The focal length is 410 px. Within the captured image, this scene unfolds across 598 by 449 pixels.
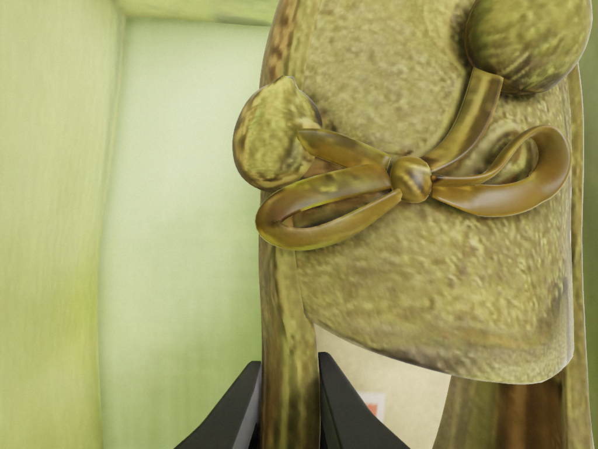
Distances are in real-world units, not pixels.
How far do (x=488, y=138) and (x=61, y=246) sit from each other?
171 mm

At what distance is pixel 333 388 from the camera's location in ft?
0.271

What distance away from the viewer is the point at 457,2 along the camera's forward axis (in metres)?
0.094

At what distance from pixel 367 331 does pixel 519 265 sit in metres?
0.033

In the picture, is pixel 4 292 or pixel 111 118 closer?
pixel 4 292

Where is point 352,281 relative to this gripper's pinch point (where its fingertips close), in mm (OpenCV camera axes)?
(13, -28, -26)

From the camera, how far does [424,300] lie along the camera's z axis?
7.8 cm

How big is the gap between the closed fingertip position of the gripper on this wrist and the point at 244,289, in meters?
0.113

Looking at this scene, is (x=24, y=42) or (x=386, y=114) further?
(x=24, y=42)

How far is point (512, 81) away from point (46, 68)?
15.5 cm

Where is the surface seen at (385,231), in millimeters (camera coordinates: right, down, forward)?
(17, 1, 82)

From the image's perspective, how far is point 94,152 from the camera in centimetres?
19.8

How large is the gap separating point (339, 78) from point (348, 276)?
0.157 feet

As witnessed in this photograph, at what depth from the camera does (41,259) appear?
0.161 metres

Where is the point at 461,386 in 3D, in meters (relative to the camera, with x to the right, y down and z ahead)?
(0.049, 0.049, 0.123)

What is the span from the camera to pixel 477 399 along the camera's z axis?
4.85 inches

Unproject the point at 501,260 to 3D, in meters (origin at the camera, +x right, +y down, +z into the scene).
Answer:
(0.040, 0.007, 0.081)

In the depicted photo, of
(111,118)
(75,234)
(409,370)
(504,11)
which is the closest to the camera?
(504,11)

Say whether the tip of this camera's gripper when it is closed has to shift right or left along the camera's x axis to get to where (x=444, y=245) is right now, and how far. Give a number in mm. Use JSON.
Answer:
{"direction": "right", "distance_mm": 31}

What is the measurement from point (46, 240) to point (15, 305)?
2.9 centimetres

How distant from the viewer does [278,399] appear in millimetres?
94

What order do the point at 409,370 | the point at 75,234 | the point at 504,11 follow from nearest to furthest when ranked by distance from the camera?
the point at 504,11 → the point at 409,370 → the point at 75,234

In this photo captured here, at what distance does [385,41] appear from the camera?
96mm

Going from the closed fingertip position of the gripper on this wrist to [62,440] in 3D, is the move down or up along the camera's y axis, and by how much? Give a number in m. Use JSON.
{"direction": "down", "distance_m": 0.055}

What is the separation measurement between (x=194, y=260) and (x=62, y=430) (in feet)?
0.311

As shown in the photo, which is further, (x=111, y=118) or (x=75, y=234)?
(x=111, y=118)

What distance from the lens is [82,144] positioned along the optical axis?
18.3 centimetres
